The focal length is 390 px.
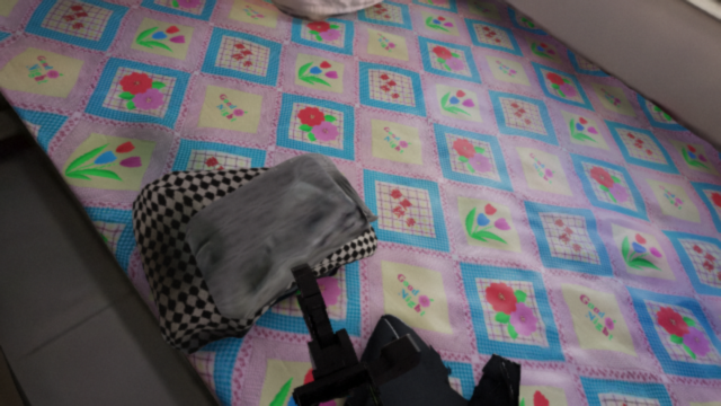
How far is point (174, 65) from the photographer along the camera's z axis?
1125mm

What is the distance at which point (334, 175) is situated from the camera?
0.772m

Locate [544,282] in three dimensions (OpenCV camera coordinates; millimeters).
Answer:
(463, 200, 984)

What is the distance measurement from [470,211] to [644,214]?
0.624 m

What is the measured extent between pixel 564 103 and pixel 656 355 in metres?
0.924

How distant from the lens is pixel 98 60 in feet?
3.524

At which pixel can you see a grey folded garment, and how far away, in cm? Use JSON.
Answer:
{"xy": [296, 213], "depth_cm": 68.9}

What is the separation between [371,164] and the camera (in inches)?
42.85

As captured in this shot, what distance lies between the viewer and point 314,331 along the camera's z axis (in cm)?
54.8

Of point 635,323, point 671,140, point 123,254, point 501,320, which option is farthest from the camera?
point 671,140

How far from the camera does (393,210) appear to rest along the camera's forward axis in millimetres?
1007

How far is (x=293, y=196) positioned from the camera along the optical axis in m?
0.701

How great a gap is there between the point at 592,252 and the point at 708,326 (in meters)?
0.343

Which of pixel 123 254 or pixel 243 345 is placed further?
pixel 123 254

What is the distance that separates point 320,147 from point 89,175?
54.3 cm

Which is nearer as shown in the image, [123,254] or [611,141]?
[123,254]

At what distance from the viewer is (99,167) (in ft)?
2.921

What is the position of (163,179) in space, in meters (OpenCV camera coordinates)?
(-0.397, -0.047, 0.790)
